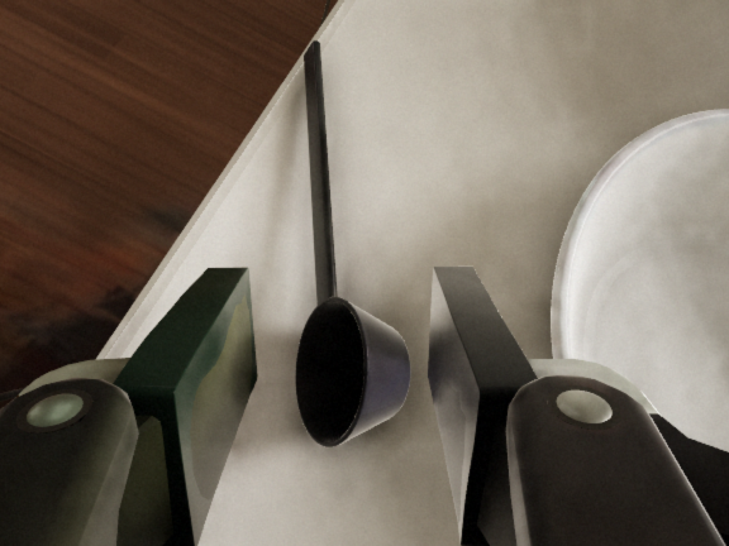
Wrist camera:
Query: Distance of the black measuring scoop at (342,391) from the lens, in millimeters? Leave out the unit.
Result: 143
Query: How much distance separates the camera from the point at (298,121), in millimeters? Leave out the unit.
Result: 164
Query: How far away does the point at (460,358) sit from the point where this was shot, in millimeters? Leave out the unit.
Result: 64
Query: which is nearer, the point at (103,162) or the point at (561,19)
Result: point at (561,19)
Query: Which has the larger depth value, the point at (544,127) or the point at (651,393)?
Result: point at (544,127)
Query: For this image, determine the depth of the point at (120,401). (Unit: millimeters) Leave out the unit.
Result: 47
